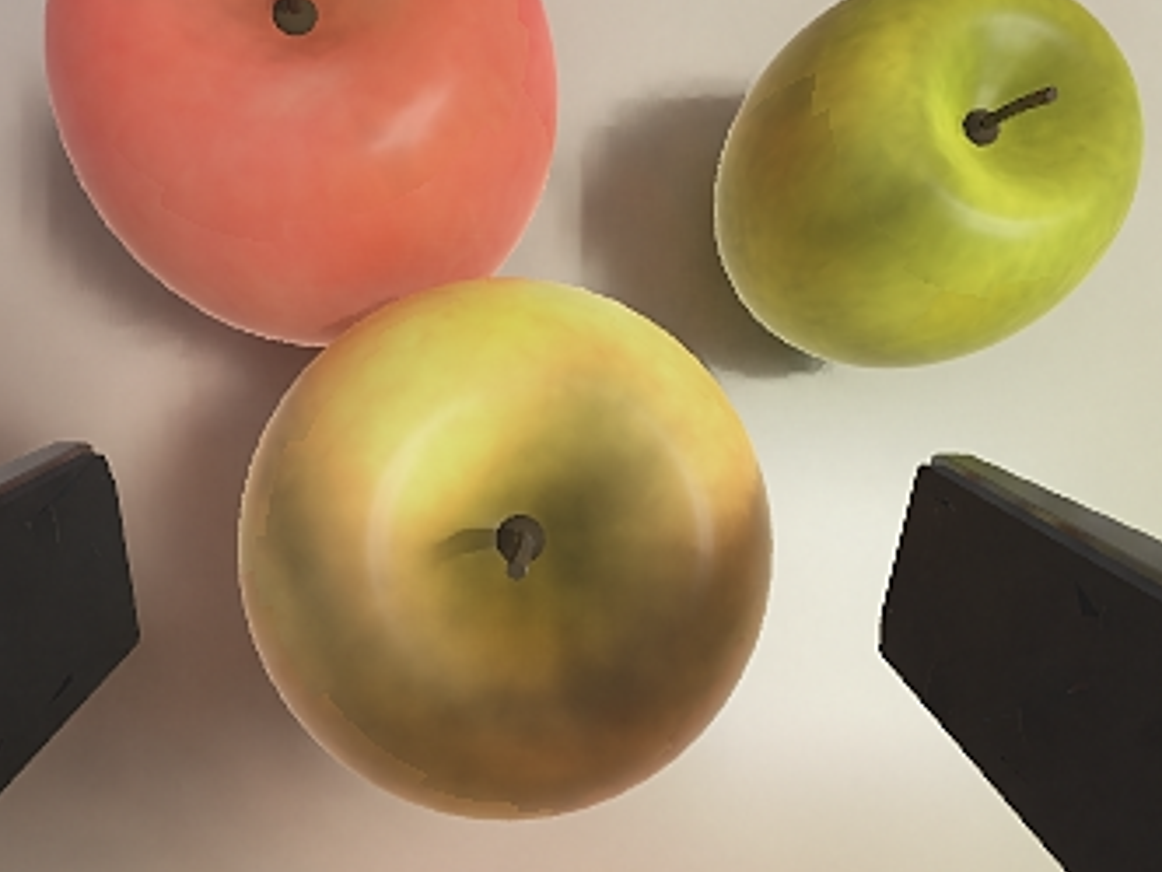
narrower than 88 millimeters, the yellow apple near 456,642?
yes
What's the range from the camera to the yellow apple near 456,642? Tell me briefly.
The range from the camera to the yellow apple near 456,642 is 75 millimeters.
